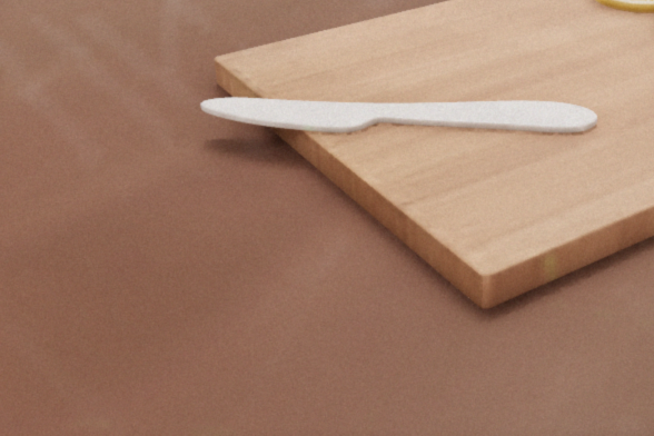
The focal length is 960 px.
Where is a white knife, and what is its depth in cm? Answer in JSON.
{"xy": [308, 110], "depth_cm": 43.0}
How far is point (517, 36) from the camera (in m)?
0.518
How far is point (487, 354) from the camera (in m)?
0.308
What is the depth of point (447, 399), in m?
0.290
